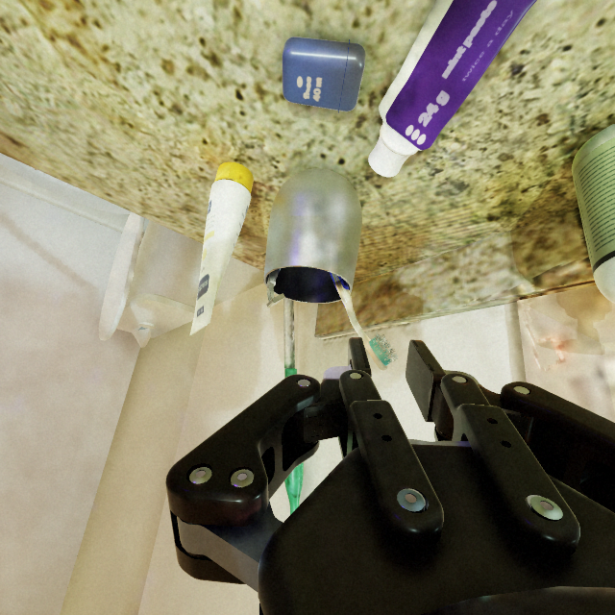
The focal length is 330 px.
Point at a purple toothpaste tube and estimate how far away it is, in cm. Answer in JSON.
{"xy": [426, 70], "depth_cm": 20.8}
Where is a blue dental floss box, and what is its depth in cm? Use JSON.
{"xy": [327, 83], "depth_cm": 21.6}
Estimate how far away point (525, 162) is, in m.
0.277
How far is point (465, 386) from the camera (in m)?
0.115
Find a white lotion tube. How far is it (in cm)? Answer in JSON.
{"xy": [232, 196], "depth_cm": 29.9}
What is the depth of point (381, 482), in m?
0.069
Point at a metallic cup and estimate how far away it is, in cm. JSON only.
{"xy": [333, 220], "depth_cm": 27.2}
